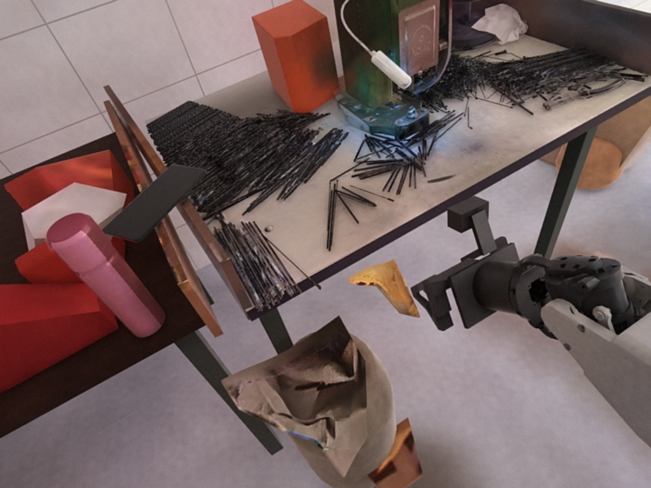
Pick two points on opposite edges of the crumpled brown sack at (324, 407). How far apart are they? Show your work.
Real size ≈ 23.8 cm
Endpoints: (291, 439), (377, 357)
Size in the image = √((377 - 291)² + (439 - 357)²) = 119 px
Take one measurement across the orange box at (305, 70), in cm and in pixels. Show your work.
Real size ≈ 26.3 cm
Endpoints: (284, 3), (317, 108)
Size in the image = √((317 - 284)² + (108 - 3)²) = 110 px
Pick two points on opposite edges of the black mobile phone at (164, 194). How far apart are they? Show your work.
Real size ≈ 17.5 cm
Endpoints: (118, 237), (194, 167)
Size in the image = √((194 - 118)² + (237 - 167)²) = 103 px
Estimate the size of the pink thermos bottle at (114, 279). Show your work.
Real size ≈ 22.5 cm
Endpoints: (58, 219), (160, 327)
Size in the image = √((160 - 58)² + (327 - 219)²) = 149 px
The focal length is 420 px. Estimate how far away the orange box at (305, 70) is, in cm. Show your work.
Distance from the camera = focal length · real size / size in the image = 420 · 26.3 / 110 = 100.4 cm
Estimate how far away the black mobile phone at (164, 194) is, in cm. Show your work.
Distance from the camera = focal length · real size / size in the image = 420 · 17.5 / 103 = 71.4 cm
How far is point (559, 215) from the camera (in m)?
1.233
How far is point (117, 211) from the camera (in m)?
0.742
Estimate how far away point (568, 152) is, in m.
1.095
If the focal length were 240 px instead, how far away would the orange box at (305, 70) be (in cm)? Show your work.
Distance from the camera = focal length · real size / size in the image = 240 · 26.3 / 110 = 57.4 cm
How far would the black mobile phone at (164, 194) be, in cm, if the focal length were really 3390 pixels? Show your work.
Distance from the camera = focal length · real size / size in the image = 3390 · 17.5 / 103 = 576.0 cm
